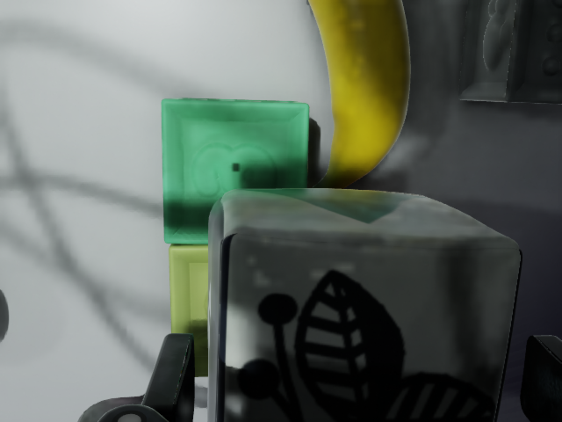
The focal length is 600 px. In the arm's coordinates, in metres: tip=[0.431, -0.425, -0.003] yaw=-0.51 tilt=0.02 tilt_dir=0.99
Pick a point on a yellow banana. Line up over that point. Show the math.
Yellow banana: pixel (357, 44)
Where the gripper would land: (322, 272)
Error right in the image ≈ 0.013 m
Error up in the image ≈ 0.087 m
Image right, in the arm's axes = (cos(yaw), sin(yaw)) = (cos(-0.51), sin(-0.51)) = (0.873, -0.488)
Image up, in the arm's axes = (-sin(yaw), cos(yaw)) = (0.488, 0.873)
Move = error right × image right + error up × image up = 0.013 × (0.873, -0.488) + 0.087 × (0.488, 0.873) = (0.054, 0.070) m
New position = tip + move = (0.431, -0.425) + (0.054, 0.070) = (0.485, -0.355) m
Length of the move = √(0.054² + 0.070²) = 0.088 m
Lined up to begin with (within 0.02 m)? 0.088 ≥ 0.02, so no
